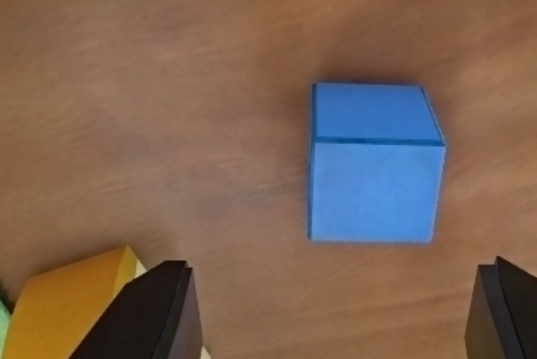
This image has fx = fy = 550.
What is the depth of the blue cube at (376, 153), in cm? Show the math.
Real size ≈ 3.9 cm
Edge pixels: (374, 242), (379, 84)
Size in pixels = √((379 − 374)² + (242 − 84)²) = 158 px
Distance = focal length × real size ÷ size in pixels = 550 × 3.9 ÷ 158 = 13.6 cm
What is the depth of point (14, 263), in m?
0.171
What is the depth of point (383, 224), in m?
0.128
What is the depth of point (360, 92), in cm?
13.7
